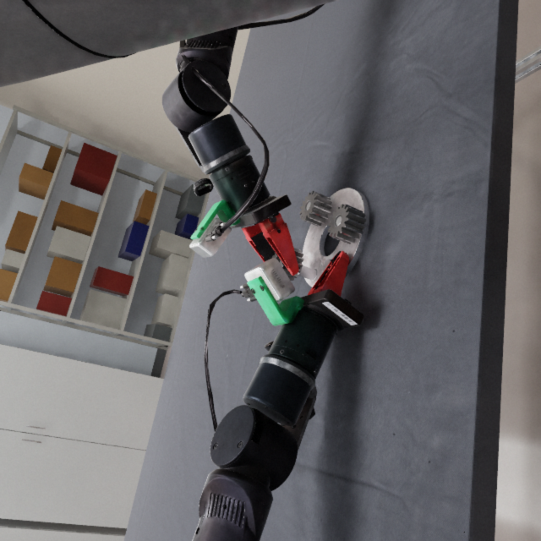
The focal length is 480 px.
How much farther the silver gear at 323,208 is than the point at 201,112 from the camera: 94 mm.
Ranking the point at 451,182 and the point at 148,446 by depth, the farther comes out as the point at 148,446.
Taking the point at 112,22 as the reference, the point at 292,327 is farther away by 389 mm.
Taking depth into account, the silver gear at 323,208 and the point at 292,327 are 208 mm apart.
